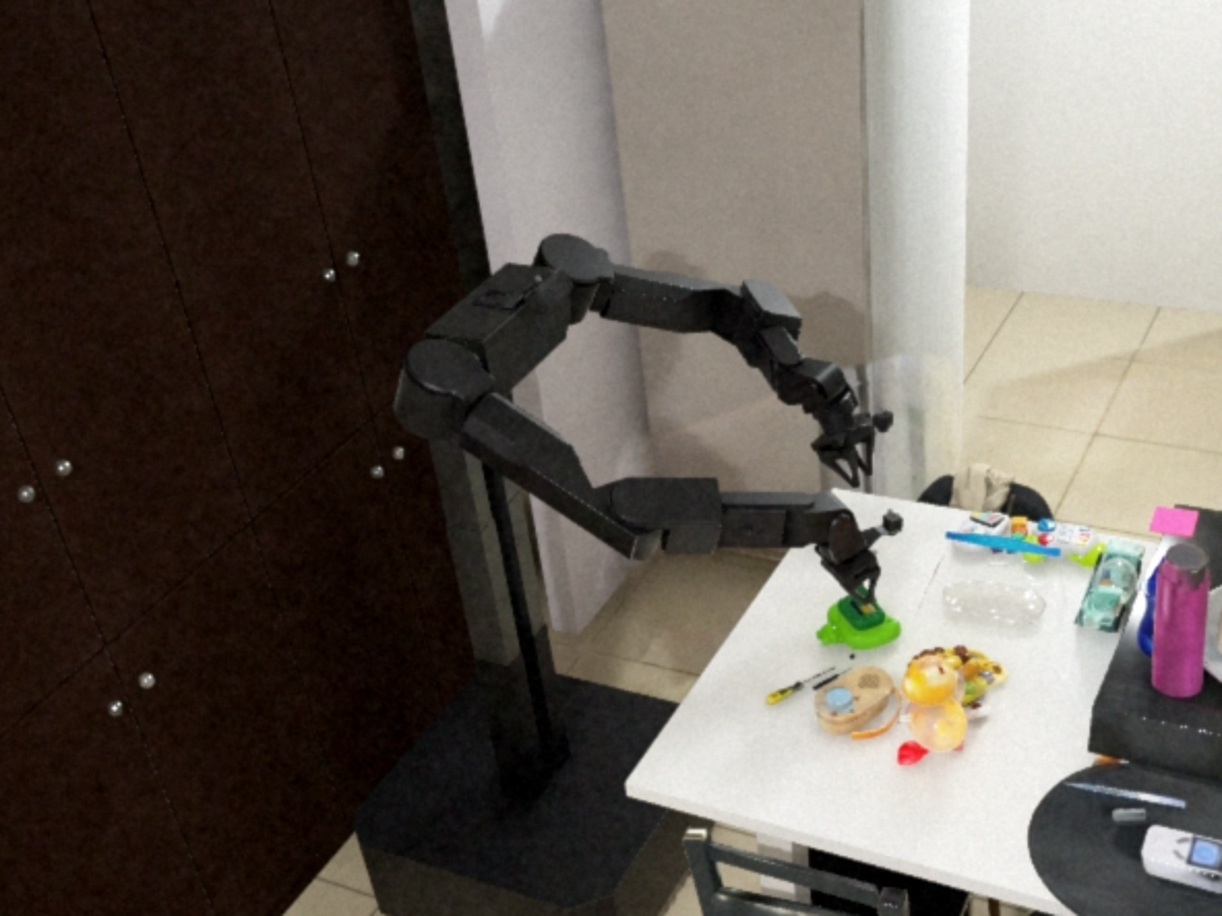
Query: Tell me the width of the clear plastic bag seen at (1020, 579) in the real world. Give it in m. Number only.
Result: 0.22
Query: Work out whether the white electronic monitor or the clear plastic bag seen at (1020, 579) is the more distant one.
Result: clear plastic bag
